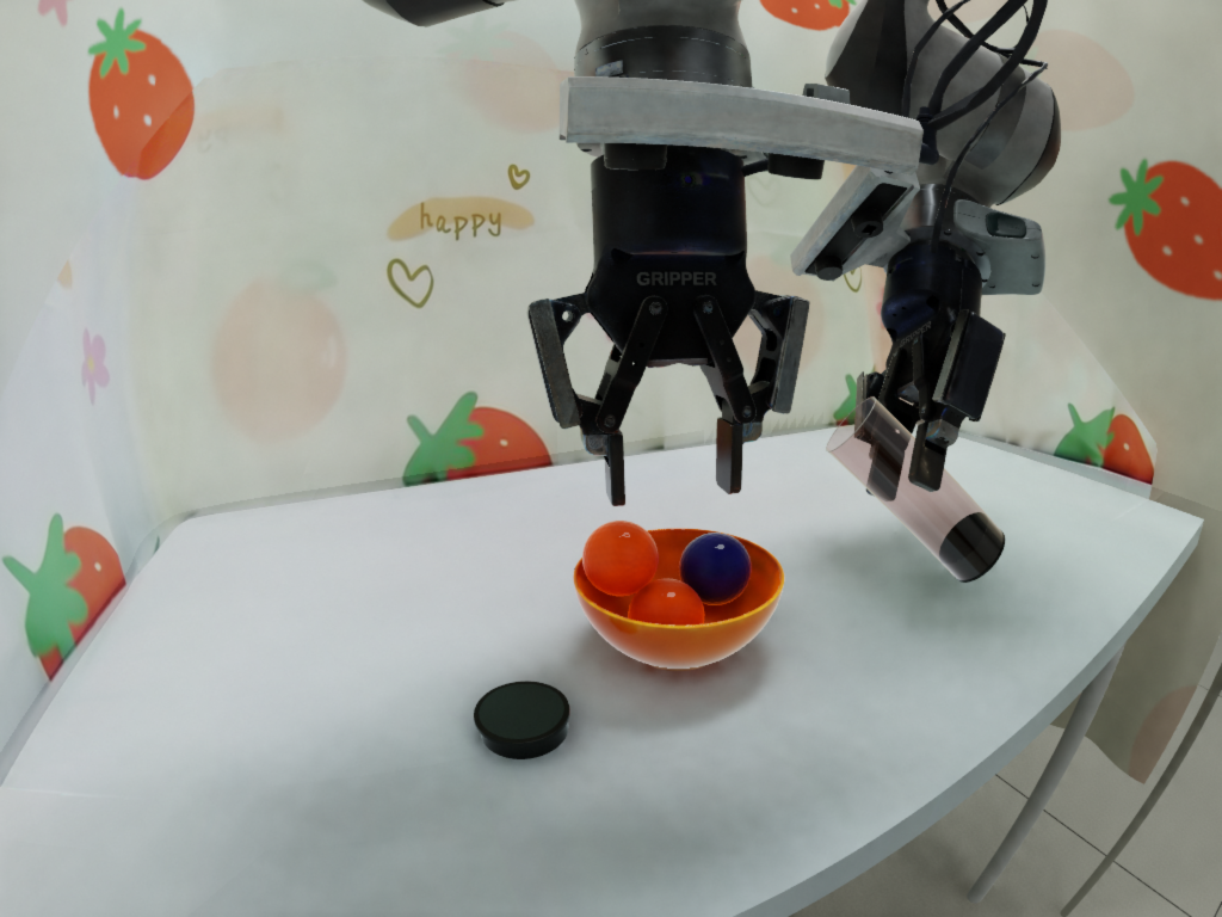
Input: whats closer to the camera the black cap at (531, 730) or the blue ball at (702, 566)
Answer in a sentence.
Output: It looks like the black cap is nearer.
Input: how wide the orange ball at (628, 562) is (centimetres)? Tell me briefly.
Output: Somewhere near 4.2 cm.
Input: If I'm looking through this camera, how far away is the orange ball at (628, 562) (centimetres)? Answer in a sentence.
Output: I'd say 29.2 cm.
